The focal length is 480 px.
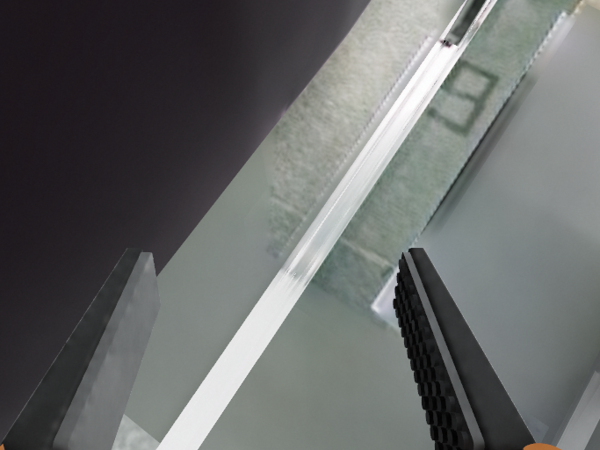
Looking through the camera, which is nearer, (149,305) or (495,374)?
(495,374)

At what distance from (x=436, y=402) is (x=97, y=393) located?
0.073 meters

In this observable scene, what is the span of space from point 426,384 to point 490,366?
1.7 centimetres

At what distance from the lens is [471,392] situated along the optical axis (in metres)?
0.096

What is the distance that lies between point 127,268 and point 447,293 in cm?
8.4

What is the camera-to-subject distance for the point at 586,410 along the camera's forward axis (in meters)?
0.984

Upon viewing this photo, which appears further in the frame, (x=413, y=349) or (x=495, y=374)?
(x=413, y=349)

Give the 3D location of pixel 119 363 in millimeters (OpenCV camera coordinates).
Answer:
(-42, 32, 111)

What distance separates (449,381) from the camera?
0.101 m

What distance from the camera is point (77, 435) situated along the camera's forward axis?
0.089 m

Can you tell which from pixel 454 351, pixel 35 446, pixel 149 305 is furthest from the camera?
pixel 149 305

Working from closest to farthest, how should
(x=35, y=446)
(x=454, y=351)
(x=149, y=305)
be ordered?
1. (x=35, y=446)
2. (x=454, y=351)
3. (x=149, y=305)

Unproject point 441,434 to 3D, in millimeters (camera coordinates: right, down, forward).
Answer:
(30, 44, 102)

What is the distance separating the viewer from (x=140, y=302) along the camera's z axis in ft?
0.420

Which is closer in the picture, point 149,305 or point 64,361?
point 64,361

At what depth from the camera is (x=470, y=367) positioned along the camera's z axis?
102 mm

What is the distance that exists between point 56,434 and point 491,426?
0.079 metres

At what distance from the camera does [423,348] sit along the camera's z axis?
11.6 cm

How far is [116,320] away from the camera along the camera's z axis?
0.113 metres

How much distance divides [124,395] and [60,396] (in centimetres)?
2.3

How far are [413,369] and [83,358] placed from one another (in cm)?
7.9

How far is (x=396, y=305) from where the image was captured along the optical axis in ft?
0.478

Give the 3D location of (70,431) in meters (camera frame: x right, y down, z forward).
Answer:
(-0.042, 0.038, 0.087)
